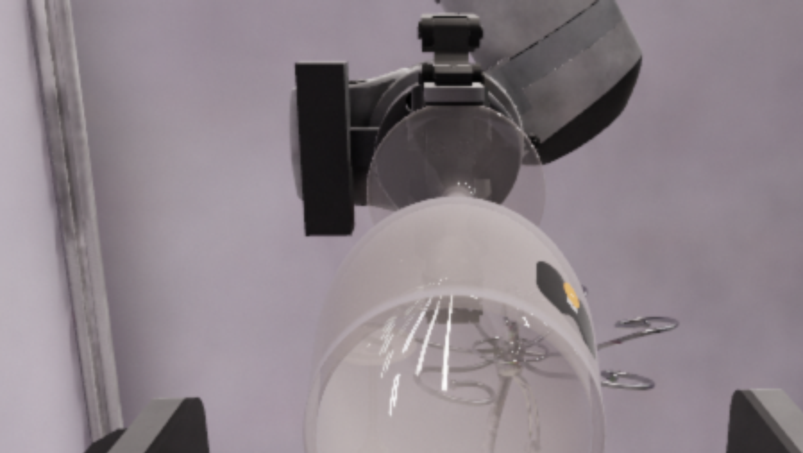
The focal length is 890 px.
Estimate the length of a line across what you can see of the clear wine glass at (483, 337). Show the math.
Physical size ≈ 4.9 cm
Edges: (315, 337), (595, 337)
Apparent size = 595 − 315 = 280 px
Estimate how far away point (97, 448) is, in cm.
13.1
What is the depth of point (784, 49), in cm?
85.2
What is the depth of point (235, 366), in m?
0.923
